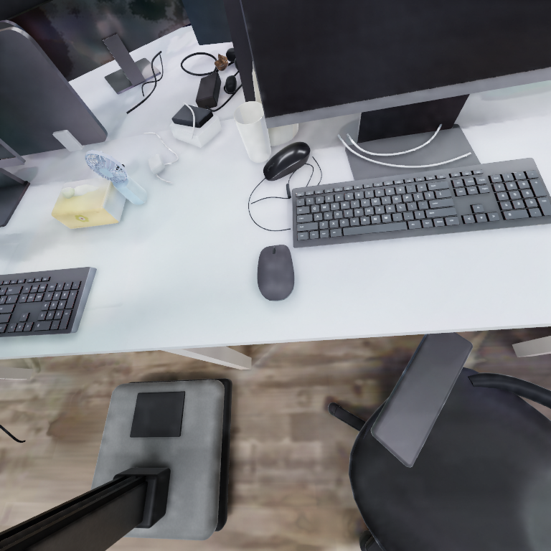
[INFO] distant one of the small blue fan at 139,197, the point at 206,482: point at 206,482
[INFO] sensor-to-white cup at 250,119 distance (cm): 54.0
[INFO] depth reading for the white rectangular box at 214,125 (cm): 62.0
[INFO] the yellow tissue box at 90,194 depth from viewpoint (cm): 53.8
[INFO] the grey computer mouse at 270,282 depth (cm): 40.3
[INFO] farther of the black computer mouse at 295,155 and the point at 410,181: black computer mouse at 295,155
